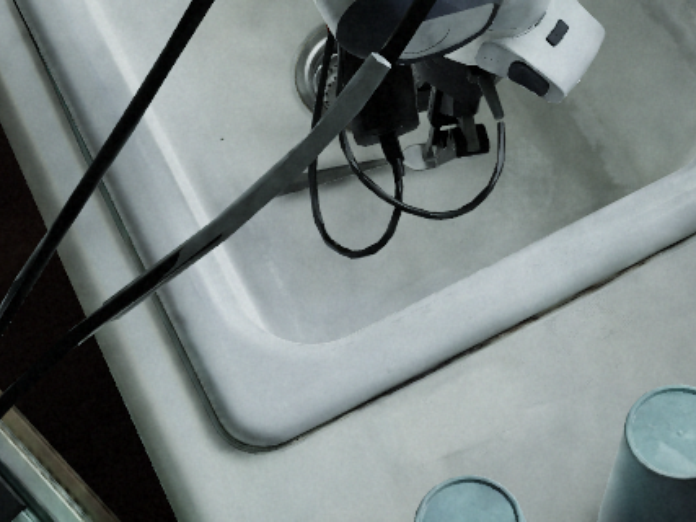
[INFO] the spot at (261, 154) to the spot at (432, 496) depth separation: 0.446 m
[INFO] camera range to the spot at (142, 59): 1.083 m
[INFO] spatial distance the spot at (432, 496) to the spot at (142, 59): 0.601 m
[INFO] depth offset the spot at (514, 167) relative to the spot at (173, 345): 0.233 m
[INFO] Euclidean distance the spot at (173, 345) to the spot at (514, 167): 0.376 m
